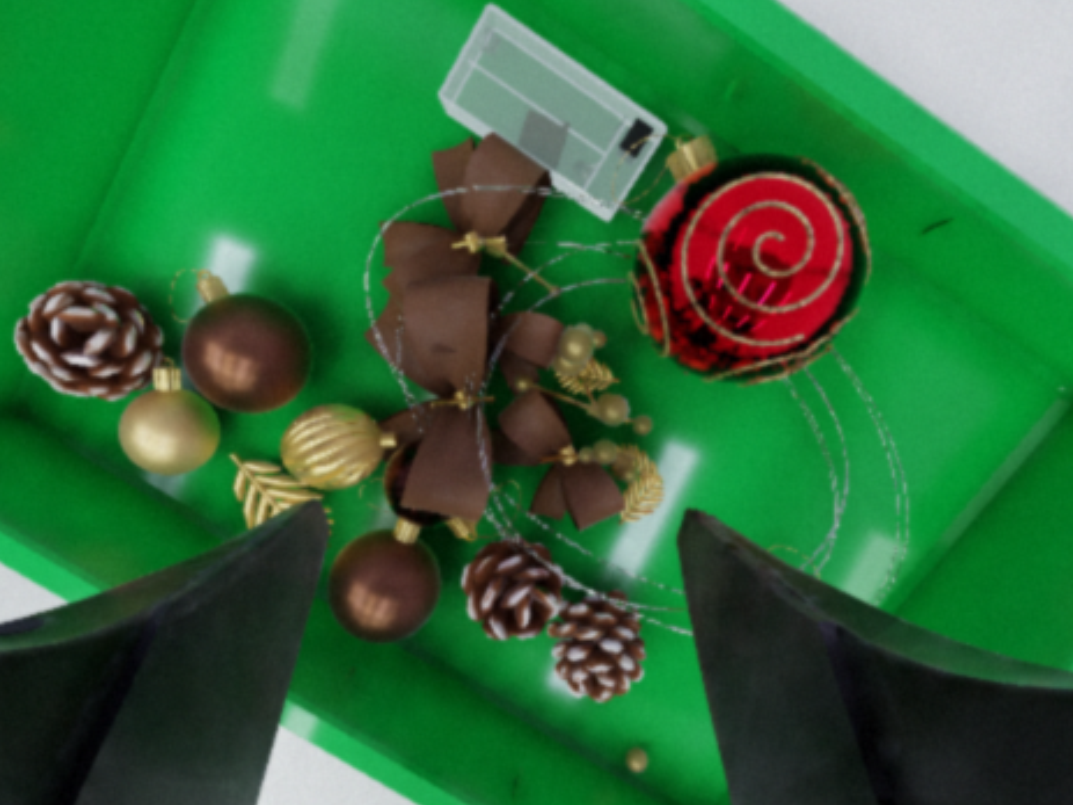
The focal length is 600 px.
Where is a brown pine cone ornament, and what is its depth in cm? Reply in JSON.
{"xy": [119, 353], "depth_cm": 19.5}
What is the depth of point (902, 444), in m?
0.218
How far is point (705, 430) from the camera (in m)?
0.220
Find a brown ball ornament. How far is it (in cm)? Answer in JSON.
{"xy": [230, 367], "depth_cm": 18.3}
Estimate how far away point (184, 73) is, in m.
0.204
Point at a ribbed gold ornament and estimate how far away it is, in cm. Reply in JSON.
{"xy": [327, 437], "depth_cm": 19.7}
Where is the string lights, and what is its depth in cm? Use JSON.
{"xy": [536, 80], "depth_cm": 18.3}
